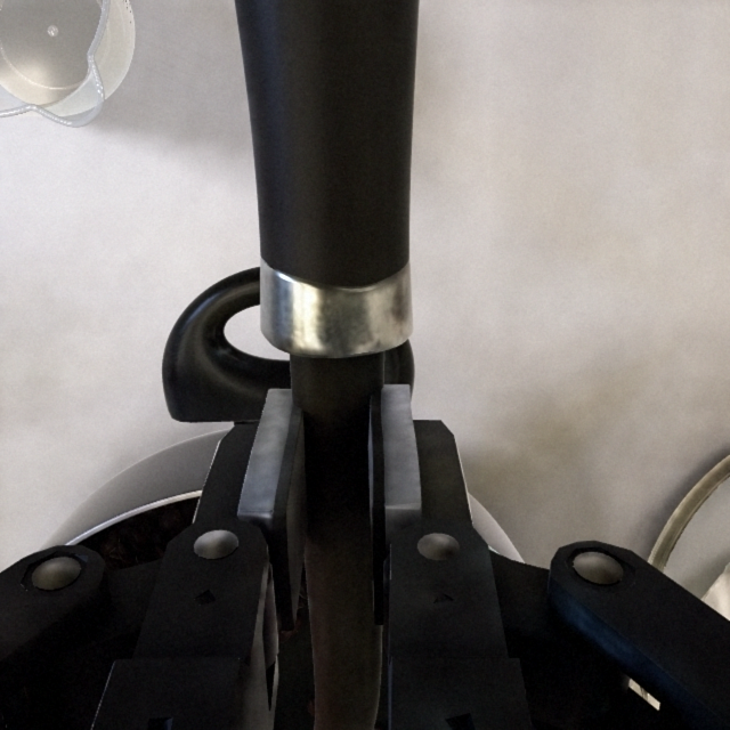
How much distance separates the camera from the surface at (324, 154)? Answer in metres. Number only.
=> 0.109
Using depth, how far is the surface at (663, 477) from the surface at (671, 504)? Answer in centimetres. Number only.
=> 1.5
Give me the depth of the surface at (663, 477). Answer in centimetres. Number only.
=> 39.0
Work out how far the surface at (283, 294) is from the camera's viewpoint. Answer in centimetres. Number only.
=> 11.7
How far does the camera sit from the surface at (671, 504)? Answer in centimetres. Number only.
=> 39.4
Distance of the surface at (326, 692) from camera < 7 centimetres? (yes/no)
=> No
